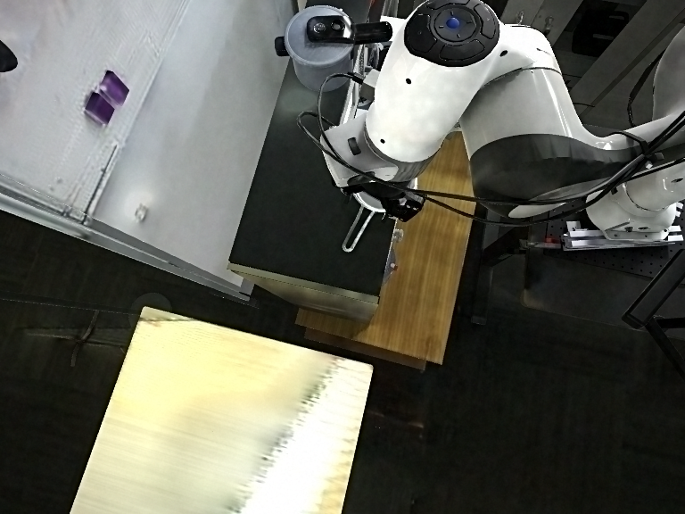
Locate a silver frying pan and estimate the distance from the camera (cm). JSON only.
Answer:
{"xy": [374, 203], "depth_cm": 69.9}

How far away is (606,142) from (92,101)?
28.85 inches

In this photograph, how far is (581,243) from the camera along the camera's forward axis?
1.03m

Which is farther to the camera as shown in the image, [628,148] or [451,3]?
[628,148]

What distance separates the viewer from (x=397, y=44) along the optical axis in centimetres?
30.1

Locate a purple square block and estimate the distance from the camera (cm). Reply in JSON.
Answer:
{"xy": [109, 87], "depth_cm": 64.9}

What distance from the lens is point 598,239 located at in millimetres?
1027

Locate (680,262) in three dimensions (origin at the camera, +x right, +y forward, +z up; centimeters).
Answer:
(59.6, 66.1, -1.0)

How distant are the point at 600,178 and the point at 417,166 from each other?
167 mm

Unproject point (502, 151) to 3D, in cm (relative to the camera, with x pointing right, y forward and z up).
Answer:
(13.6, 31.8, 8.9)

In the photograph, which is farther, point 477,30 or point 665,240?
point 665,240

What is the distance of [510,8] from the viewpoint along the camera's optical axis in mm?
1390

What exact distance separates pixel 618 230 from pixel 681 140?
2.739 feet

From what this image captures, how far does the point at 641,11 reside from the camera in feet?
4.22

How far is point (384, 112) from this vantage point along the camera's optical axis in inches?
13.64

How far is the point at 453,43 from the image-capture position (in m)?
0.28

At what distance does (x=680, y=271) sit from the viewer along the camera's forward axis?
0.65m

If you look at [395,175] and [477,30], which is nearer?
[477,30]

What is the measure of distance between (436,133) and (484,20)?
9.2 centimetres
